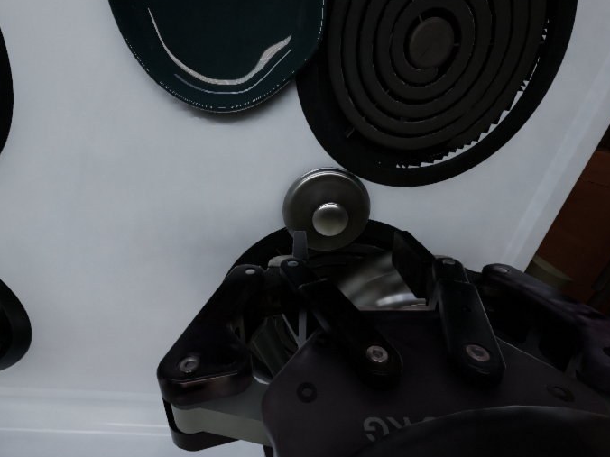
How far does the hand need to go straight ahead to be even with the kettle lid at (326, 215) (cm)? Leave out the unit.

4.5

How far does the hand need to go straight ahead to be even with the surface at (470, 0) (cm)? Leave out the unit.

5.8

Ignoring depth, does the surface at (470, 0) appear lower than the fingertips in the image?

no

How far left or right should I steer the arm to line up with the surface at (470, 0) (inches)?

right by 3.1

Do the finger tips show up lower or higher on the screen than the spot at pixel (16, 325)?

higher

